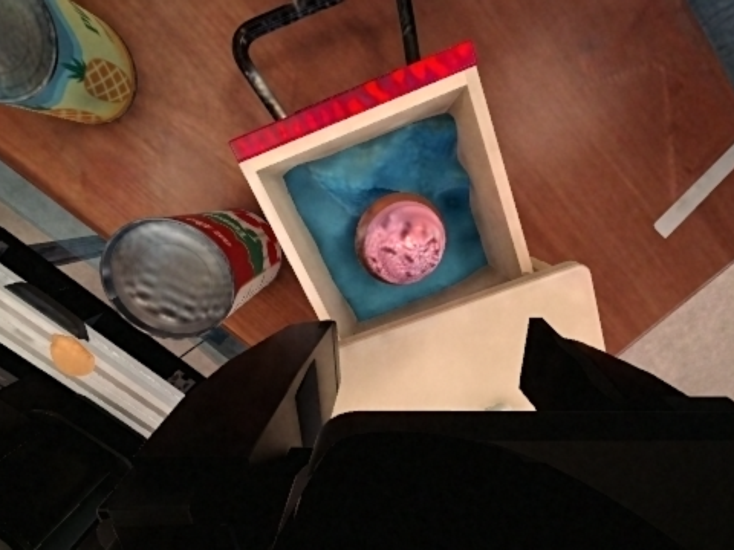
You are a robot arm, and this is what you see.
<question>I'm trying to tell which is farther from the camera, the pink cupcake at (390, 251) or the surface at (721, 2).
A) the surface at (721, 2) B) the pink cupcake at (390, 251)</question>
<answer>A</answer>
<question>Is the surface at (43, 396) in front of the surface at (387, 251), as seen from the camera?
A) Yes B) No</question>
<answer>B</answer>
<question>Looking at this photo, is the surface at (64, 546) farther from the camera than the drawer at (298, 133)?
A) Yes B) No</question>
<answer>A</answer>
